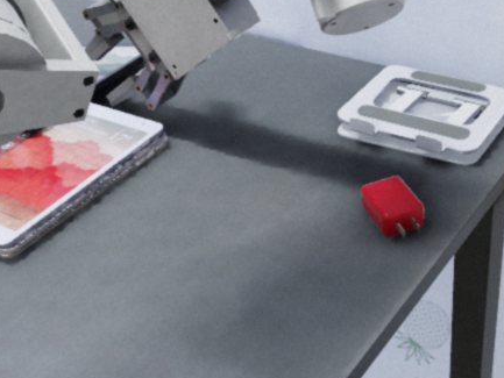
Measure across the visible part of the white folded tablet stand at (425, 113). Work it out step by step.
True span ≈ 14.4 cm
Endpoints: (352, 97), (500, 130)
Span in the image = sqrt((500 - 352)^2 + (130 - 97)^2) = 152 px
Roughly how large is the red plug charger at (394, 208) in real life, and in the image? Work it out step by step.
True span ≈ 5.1 cm
Endpoints: (374, 181), (410, 230)
Span in the image = sqrt((410 - 374)^2 + (230 - 181)^2) = 61 px
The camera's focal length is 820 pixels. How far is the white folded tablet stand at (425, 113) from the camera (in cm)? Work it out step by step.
Distance = focal length * true span / span in the image = 820 * 14.4 / 152 = 77.7 cm
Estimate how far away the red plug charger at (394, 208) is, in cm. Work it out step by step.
Distance = focal length * true span / span in the image = 820 * 5.1 / 61 = 68.6 cm
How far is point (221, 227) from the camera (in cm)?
67.7
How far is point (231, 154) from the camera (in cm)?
76.0
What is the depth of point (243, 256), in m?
0.65
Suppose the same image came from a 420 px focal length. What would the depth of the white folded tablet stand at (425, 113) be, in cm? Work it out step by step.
Distance = focal length * true span / span in the image = 420 * 14.4 / 152 = 39.8 cm
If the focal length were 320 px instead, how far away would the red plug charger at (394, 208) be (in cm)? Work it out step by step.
Distance = focal length * true span / span in the image = 320 * 5.1 / 61 = 26.8 cm
